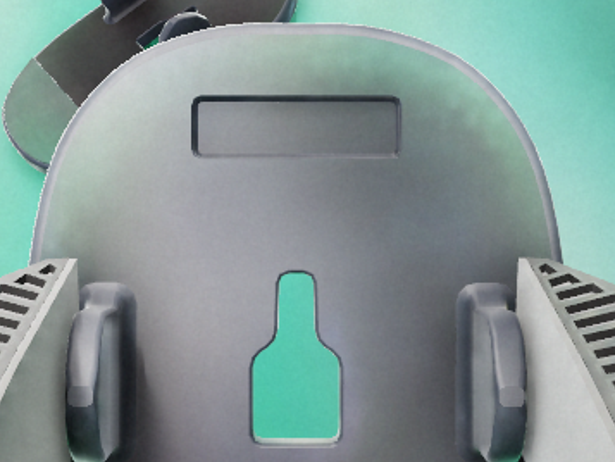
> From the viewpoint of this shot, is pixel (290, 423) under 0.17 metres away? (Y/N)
N
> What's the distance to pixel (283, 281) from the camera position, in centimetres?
41.4 centimetres
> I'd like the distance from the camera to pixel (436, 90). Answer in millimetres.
196 millimetres
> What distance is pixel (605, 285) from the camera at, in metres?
0.176 metres
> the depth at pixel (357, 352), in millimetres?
197 millimetres
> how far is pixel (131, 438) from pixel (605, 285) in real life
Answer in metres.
0.075 metres
